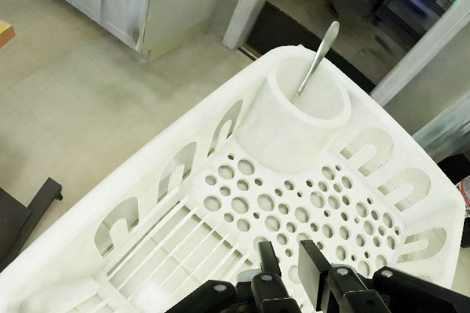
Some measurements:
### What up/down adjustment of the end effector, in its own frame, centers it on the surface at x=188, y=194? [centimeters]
1.2 cm down.

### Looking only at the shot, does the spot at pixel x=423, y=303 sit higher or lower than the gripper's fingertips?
Lower.

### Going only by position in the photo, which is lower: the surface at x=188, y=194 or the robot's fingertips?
The robot's fingertips.

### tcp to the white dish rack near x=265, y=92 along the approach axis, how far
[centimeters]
Around 20.0 cm.

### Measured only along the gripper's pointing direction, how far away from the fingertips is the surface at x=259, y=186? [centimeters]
Around 22.1 cm.

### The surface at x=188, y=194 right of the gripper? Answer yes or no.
No.

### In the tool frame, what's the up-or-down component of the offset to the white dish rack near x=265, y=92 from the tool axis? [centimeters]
10.2 cm up.

